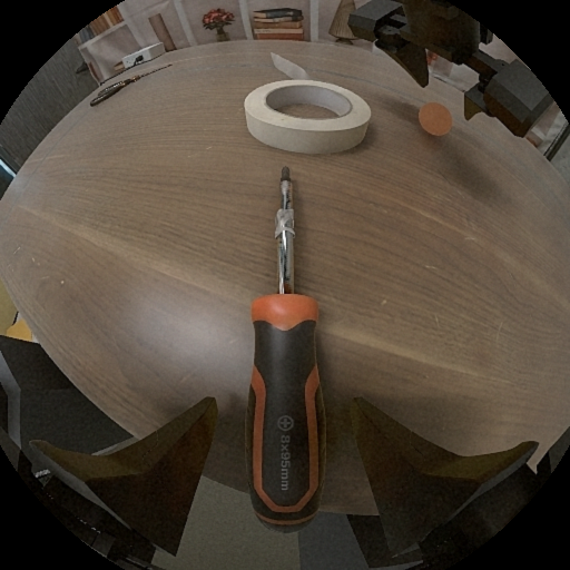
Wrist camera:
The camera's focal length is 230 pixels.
camera depth of the scissors located at 134,80 - 27.0 cm
point-to-point distance the screwdriver located at 283,406–the masking tape located at 357,115 - 21.4 cm
extra camera distance the orange ball located at 436,119 compared to the point at 231,413 - 4.8 cm
the screwdriver located at 283,406 depth estimate - 7.7 cm
the masking tape located at 357,115 camera range - 14.8 cm
depth of the point at 484,431 - 9.3 cm
nearer to lens (the point at 80,145 / the point at 85,312) - the point at 85,312
